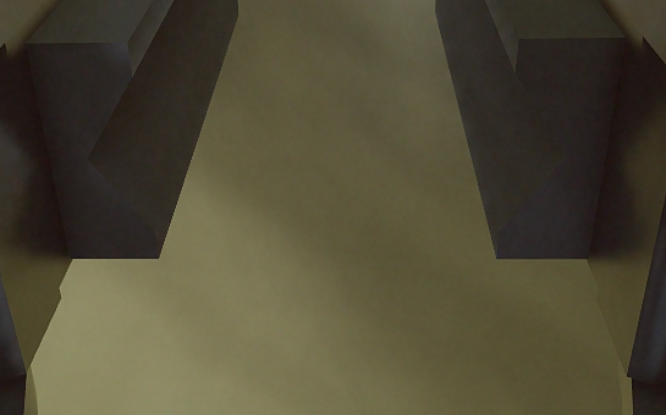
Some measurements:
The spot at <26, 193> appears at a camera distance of six centimetres.
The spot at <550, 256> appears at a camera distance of seven centimetres.
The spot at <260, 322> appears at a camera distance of eighteen centimetres.
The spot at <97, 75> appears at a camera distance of six centimetres.
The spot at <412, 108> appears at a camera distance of sixteen centimetres.
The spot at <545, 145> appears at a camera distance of seven centimetres.
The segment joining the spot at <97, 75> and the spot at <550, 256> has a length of four centimetres.
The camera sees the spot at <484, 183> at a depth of eight centimetres.
